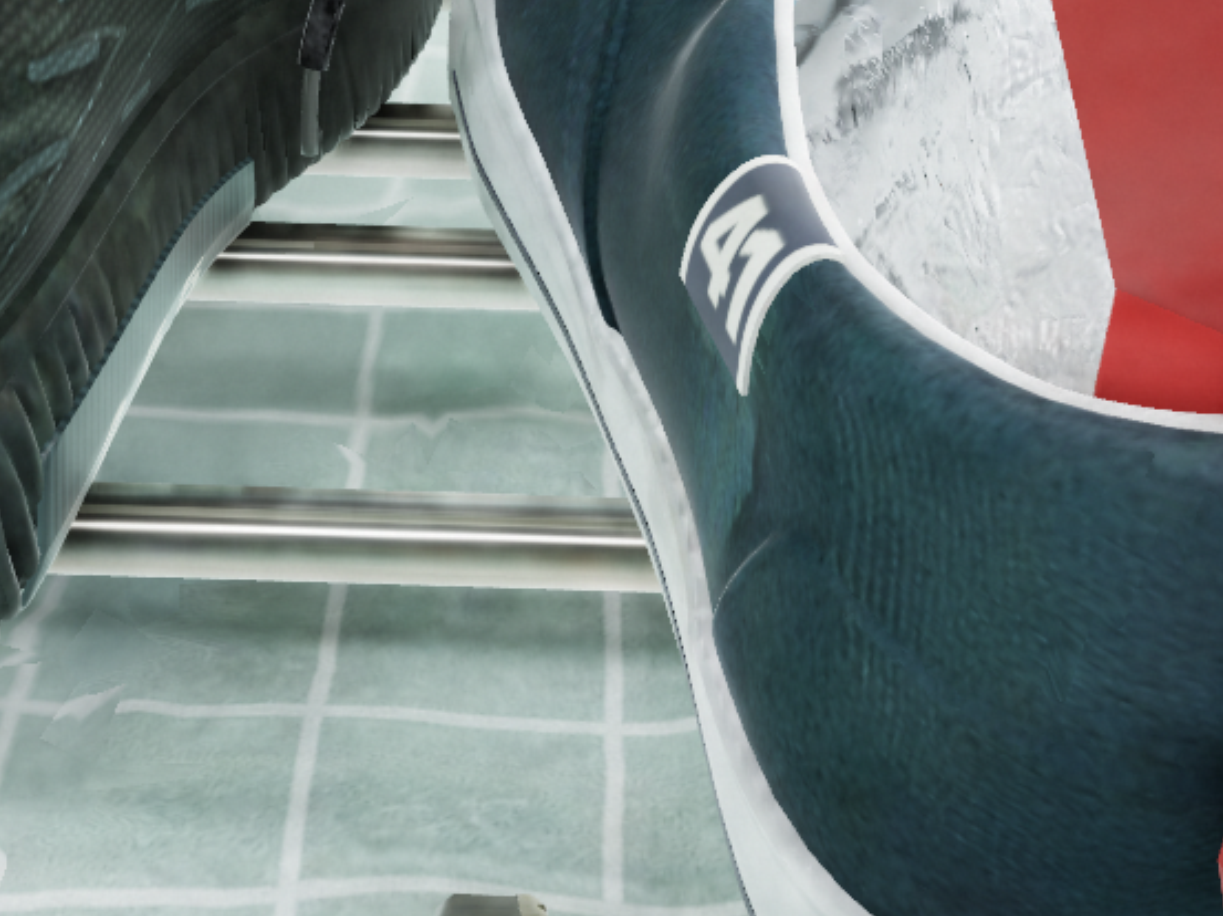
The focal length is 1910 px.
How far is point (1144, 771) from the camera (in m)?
0.134
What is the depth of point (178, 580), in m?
0.328
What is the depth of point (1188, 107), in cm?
11.1
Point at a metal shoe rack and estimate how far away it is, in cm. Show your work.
Location: (288, 516)
Edges: (353, 581), (356, 489)
Size in the image = sqrt((356 - 353)^2 + (581 - 489)^2) = 92 px
Physical size: about 1.1 cm
Depth = focal length * physical size / size in the image = 1910 * 1.1 / 92 = 22.8 cm
